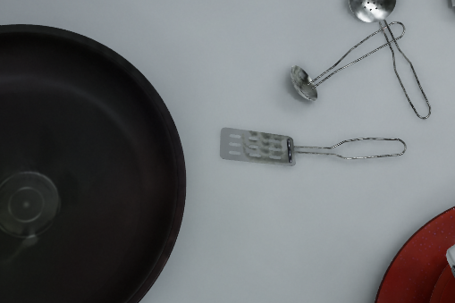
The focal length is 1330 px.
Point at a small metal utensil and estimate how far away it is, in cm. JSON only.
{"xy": [286, 143], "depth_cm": 123.7}
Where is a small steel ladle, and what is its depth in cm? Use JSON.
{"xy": [303, 82], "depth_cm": 125.1}
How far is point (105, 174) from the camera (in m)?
1.231
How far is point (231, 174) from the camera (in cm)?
123.2
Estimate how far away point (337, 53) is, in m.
1.264
